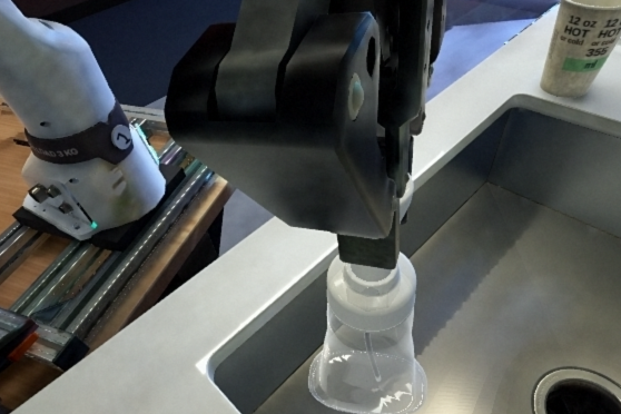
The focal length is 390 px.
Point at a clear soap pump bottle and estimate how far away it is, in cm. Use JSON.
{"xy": [345, 356], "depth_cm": 20.1}
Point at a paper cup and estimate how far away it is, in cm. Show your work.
Pixel: (598, 33)
Endpoints: (556, 17), (611, 52)
Apparent span = √((611 - 556)² + (52 - 17)²) = 65 px
Actual span ≈ 7.9 cm
Depth = focal length · actual span / apparent span = 390 · 7.9 / 65 = 47.4 cm
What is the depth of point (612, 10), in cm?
44.2
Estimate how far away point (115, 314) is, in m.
0.53
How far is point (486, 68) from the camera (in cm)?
60.5
